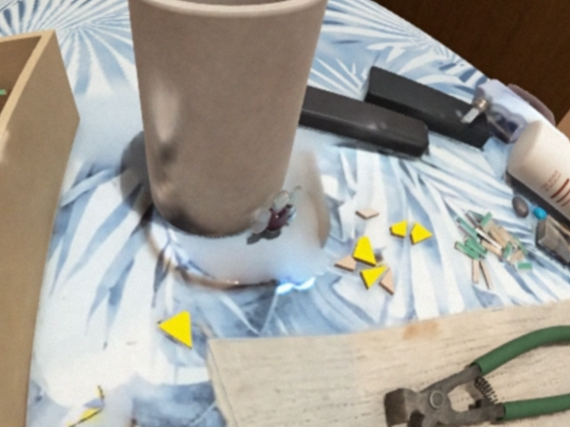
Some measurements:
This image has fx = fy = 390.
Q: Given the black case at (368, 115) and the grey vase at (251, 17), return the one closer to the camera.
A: I'd say the grey vase.
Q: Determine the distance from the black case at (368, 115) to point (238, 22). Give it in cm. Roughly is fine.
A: It comes to 20 centimetres.
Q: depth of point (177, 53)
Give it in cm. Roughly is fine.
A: Maybe 14 centimetres.
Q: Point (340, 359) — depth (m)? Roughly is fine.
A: Roughly 0.21 metres.
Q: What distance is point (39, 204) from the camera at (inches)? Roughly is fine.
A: It's about 8 inches away.
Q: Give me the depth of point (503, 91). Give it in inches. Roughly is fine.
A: 14 inches or so.
